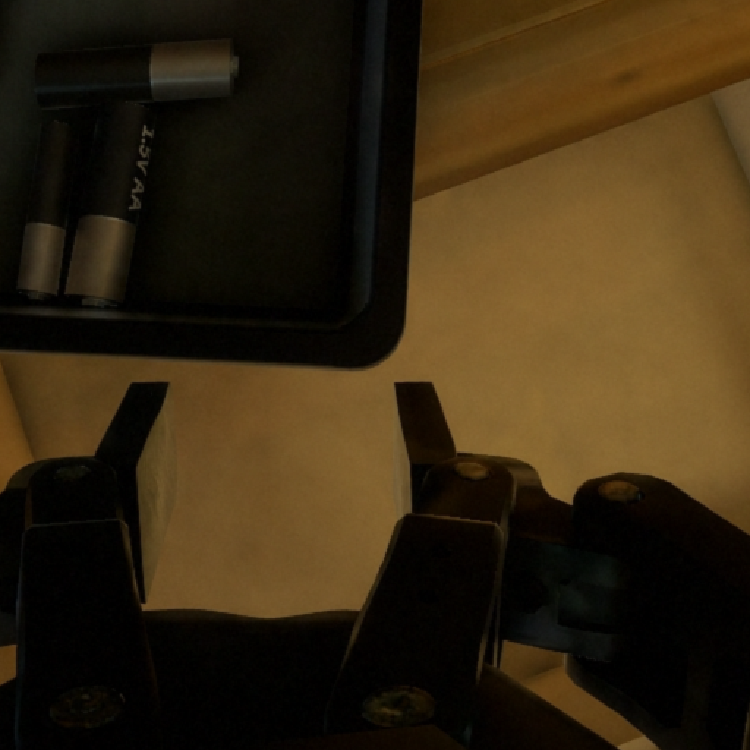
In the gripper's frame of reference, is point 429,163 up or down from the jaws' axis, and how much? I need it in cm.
up 3.1 cm
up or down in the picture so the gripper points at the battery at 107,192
up
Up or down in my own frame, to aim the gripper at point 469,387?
down
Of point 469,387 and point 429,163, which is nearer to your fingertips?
point 429,163
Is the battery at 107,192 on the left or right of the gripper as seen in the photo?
left
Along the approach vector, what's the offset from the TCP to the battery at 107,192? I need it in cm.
approximately 8.5 cm
